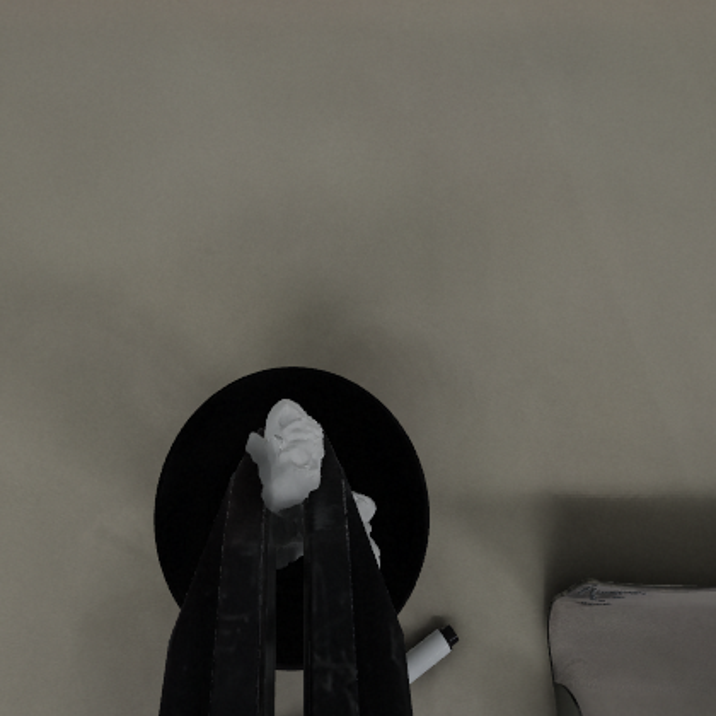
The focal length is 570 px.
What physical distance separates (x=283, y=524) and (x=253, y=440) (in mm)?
16

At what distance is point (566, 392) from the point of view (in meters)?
0.326

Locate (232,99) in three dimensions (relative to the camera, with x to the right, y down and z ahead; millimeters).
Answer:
(-86, -178, 361)

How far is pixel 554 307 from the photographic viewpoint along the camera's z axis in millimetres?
339

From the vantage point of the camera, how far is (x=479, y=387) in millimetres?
322

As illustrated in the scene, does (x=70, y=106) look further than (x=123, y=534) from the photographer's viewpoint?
Yes

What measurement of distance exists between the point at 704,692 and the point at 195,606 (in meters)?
0.278

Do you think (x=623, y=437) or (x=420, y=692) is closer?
(x=420, y=692)

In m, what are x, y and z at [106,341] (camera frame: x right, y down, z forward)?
(-0.140, -0.010, 0.309)

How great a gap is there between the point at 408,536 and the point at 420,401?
127mm

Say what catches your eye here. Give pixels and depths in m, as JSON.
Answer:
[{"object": "white crumpled tissue", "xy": [294, 454], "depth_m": 0.104}]

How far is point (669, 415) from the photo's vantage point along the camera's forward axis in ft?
1.076

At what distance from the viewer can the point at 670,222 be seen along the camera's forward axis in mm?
362

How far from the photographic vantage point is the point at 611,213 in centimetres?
36.0

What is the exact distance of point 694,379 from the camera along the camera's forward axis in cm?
33.5

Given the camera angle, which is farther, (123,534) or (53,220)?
(53,220)

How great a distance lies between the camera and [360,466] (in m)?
0.249

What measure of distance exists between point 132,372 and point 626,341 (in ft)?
0.891
